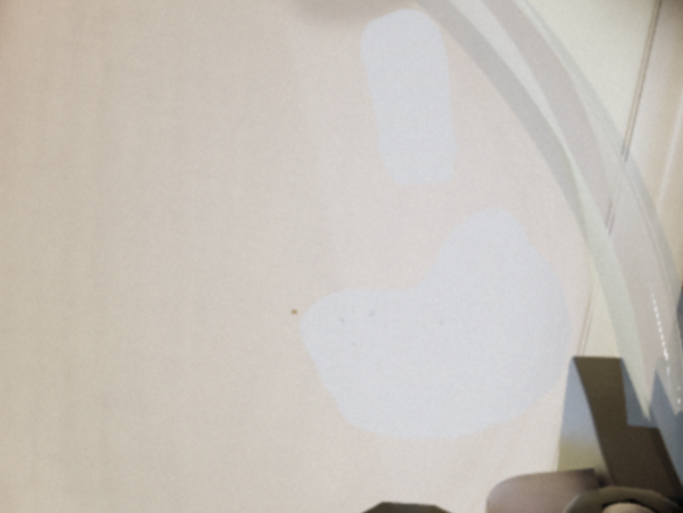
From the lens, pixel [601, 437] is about 0.144 meters away.
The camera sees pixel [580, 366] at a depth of 0.162 meters.
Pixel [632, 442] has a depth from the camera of 0.143 meters.
